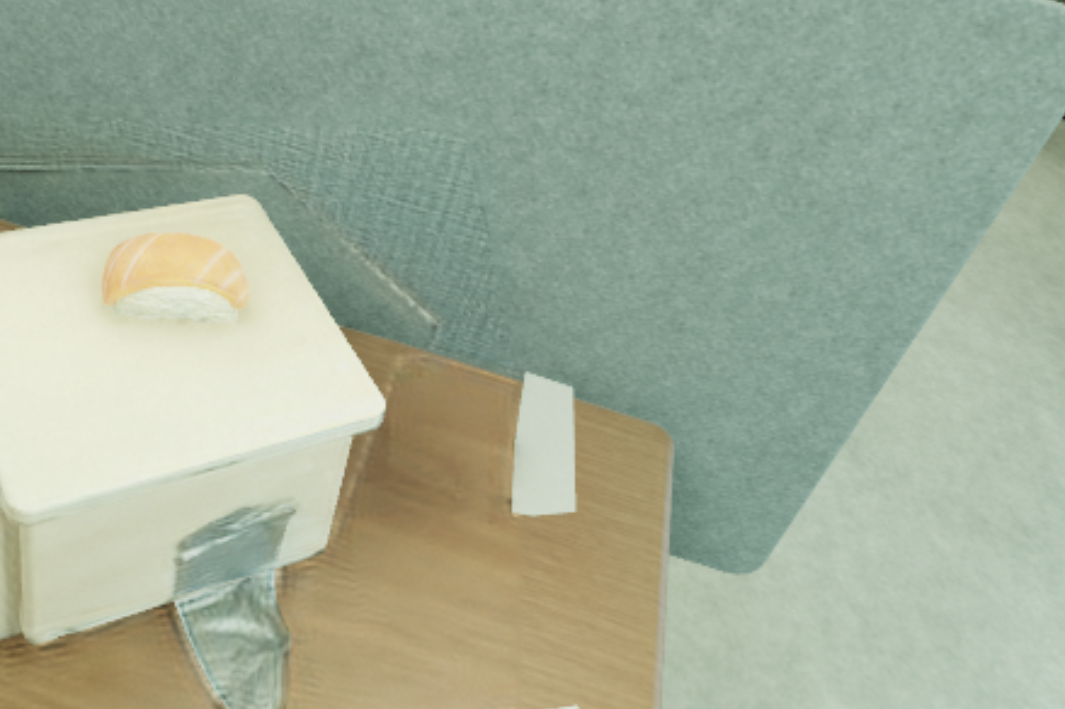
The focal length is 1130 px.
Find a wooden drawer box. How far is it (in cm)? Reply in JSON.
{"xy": [107, 532], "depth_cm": 42.9}
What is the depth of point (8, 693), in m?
0.438
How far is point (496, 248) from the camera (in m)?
0.595
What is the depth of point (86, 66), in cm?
58.9
